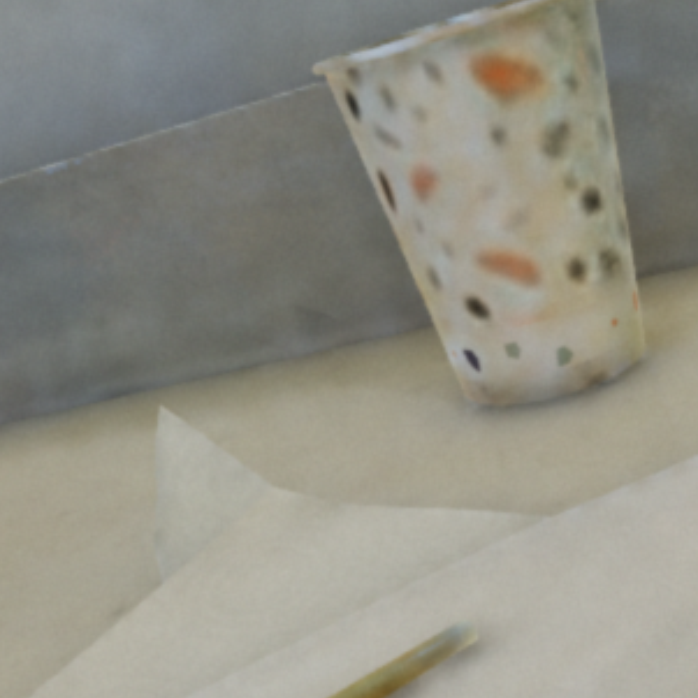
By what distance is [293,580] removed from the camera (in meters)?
0.29

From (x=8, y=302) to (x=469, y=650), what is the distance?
369mm

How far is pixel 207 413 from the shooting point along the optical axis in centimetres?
48.2

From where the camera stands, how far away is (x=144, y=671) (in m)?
0.27

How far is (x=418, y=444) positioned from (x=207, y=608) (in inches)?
4.18

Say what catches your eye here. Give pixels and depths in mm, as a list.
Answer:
- spotted cup (485, 119): 346 mm

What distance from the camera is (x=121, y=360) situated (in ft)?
1.79

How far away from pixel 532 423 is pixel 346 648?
0.13 m

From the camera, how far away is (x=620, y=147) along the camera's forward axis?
18.29 inches

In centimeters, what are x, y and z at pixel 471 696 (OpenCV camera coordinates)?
(2.0, 5.7, 21.2)

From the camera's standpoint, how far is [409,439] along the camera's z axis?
38.2cm

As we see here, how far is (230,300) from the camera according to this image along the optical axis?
20.65 inches

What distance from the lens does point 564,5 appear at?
1.138 feet

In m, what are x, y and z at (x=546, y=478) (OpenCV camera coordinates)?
(0.049, 0.032, 0.322)
